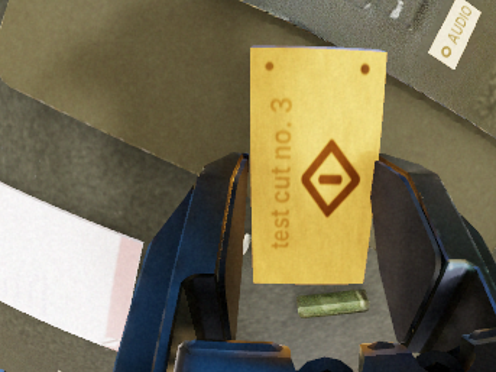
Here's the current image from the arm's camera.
[request] Please report the distance between the fingertips and the small green rod.
[reply] 11.1cm
[request] Is the white notepad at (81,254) positioned less than 29cm from the arm's fingertips?
[reply] Yes
